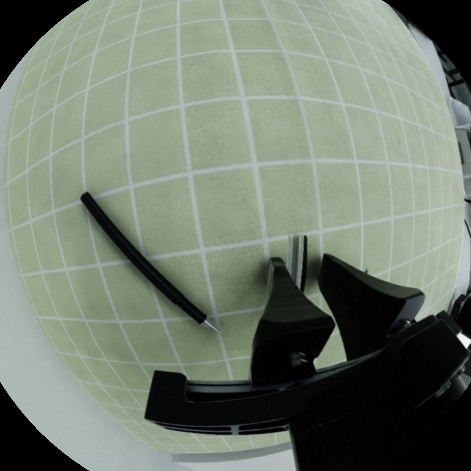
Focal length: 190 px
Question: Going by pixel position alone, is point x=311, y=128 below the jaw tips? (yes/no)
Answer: no

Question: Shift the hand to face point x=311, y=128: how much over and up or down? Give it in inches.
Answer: 0.4 inches right, 3.5 inches up

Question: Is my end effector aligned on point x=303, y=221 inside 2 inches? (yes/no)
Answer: yes

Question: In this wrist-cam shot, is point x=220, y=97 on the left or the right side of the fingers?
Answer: left

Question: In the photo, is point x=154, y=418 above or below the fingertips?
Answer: below

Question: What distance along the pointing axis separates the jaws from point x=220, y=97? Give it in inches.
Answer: approx. 1.1 inches

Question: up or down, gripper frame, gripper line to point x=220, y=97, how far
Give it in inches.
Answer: 4.2 inches up

